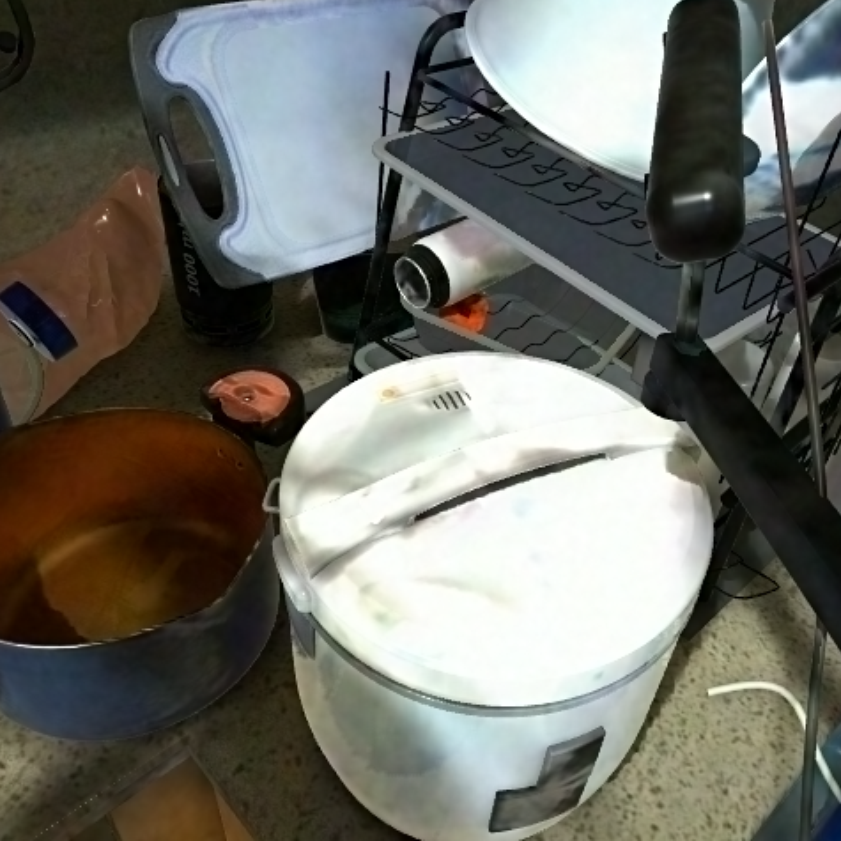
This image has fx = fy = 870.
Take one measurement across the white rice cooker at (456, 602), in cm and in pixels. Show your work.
True span: about 31.1 cm
Opposite edges: (366, 807), (561, 365)
Apparent span = sqrt((561 - 366)^2 + (807 - 365)^2) = 483 px
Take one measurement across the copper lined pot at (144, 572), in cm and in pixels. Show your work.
True span: about 24.2 cm
Opposite edges: (48, 736), (95, 409)
Apparent span = sqrt((95 - 48)^2 + (736 - 409)^2) = 330 px
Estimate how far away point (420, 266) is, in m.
0.839
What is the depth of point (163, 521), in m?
0.764
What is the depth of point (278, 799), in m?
0.606
